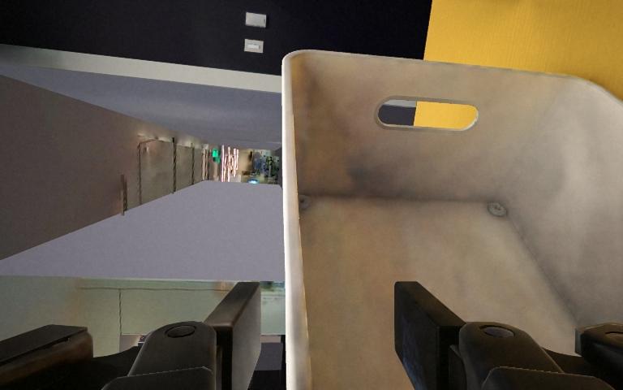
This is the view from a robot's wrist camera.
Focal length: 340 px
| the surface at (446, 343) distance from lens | 0.068m. |
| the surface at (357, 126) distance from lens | 0.337m. |
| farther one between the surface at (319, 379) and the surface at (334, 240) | The surface at (334, 240). |
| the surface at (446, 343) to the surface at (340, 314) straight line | 0.227m. |
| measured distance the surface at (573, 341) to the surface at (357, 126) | 0.268m. |
